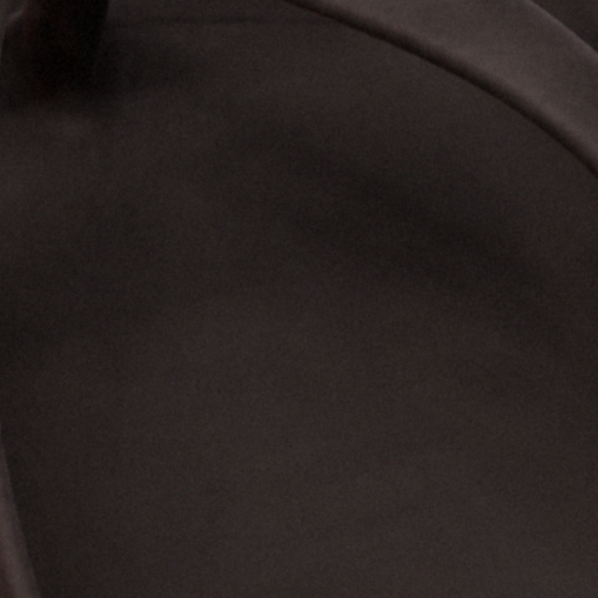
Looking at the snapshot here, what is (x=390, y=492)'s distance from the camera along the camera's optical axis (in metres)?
0.42

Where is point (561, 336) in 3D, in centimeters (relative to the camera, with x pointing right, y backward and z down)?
(2.7, -43.2, 0.4)

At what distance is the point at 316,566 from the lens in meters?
0.41

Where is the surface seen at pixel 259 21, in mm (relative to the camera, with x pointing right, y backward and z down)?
(-4, -470, -31)

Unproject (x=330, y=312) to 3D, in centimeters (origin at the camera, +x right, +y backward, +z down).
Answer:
(0.3, -43.9, 0.1)

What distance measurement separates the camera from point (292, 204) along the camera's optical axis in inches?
17.76

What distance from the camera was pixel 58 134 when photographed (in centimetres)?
45.7

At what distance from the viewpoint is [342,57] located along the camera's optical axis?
46.7cm

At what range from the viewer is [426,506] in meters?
0.42

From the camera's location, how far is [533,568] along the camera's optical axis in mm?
407

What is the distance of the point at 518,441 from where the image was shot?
1.382 ft

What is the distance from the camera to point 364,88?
46.3cm
